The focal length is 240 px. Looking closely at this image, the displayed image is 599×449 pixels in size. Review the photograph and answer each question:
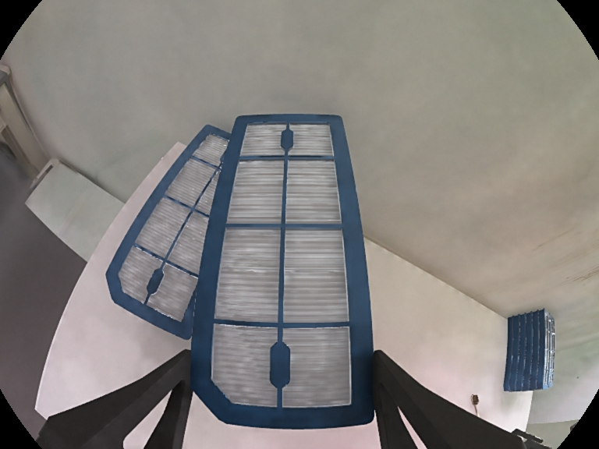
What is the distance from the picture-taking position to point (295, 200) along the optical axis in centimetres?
13.9

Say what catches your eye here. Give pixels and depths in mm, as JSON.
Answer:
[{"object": "blue filter", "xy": [544, 319], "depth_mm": 315}]

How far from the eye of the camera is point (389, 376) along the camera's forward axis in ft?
0.233

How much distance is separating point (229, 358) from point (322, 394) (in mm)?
46

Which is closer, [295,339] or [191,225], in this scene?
[295,339]

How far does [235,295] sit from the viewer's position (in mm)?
111

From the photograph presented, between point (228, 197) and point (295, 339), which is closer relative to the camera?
point (295, 339)

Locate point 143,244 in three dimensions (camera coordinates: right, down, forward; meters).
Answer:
(-0.131, 0.017, 0.167)

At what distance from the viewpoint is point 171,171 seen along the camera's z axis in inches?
7.85

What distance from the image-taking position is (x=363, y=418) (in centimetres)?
7.9

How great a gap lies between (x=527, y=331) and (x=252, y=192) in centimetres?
69.4

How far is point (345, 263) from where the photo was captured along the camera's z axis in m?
0.116

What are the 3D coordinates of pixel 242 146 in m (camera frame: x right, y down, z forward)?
(-0.041, -0.057, 0.160)

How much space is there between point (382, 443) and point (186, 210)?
21.5 cm

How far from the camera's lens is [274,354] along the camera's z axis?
94 millimetres

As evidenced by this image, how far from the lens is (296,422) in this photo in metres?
0.078

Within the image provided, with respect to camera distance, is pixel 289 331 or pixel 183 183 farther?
pixel 183 183

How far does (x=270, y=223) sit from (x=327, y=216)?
33 millimetres
